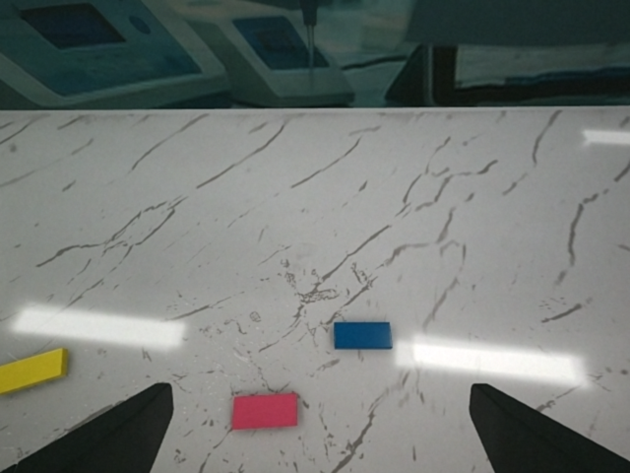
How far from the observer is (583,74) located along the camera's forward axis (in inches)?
20.99

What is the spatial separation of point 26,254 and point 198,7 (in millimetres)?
399

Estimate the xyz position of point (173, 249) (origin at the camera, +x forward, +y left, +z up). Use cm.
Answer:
(28.3, 12.9, -1.2)

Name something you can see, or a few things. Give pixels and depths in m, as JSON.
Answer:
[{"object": "crimson domino", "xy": [251, 409], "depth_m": 0.212}, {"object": "blue domino", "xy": [356, 340], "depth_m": 0.235}, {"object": "yellow domino", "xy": [35, 365], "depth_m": 0.227}]

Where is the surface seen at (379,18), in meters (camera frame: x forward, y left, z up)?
(0.451, -0.094, 0.317)

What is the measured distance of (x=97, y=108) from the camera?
65.1 centimetres

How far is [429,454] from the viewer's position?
0.671 feet

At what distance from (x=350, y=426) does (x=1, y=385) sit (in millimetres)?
248

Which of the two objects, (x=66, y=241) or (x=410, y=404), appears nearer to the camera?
(x=410, y=404)

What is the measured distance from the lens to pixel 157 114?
0.38m

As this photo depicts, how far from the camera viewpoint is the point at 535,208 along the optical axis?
305 millimetres

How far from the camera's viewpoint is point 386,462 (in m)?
0.20

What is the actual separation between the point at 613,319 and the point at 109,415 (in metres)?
0.34

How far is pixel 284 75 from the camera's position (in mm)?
561

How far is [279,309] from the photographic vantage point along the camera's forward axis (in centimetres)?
25.4

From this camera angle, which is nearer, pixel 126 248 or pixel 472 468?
pixel 472 468

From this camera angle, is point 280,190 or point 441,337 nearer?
point 441,337

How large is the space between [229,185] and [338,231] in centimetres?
12.3
